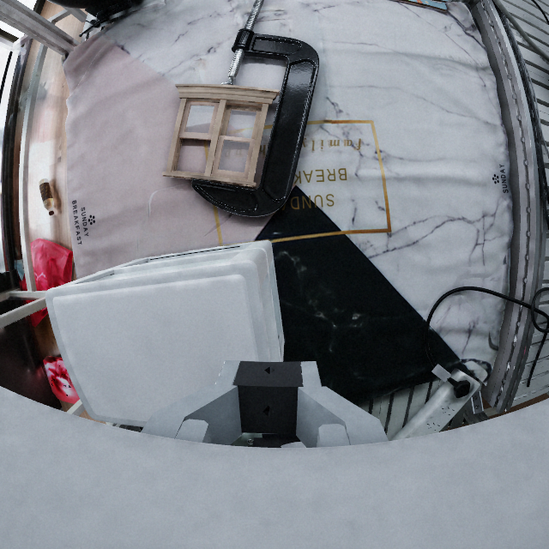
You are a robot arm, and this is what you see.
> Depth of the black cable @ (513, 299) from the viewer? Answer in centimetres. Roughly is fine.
35
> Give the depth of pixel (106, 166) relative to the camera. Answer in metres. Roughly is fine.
0.39
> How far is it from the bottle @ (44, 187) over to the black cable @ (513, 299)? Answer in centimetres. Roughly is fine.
186
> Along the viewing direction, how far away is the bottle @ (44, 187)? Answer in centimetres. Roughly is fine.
109
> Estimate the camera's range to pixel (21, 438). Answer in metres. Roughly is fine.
0.03
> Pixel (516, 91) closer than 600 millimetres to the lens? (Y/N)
Y
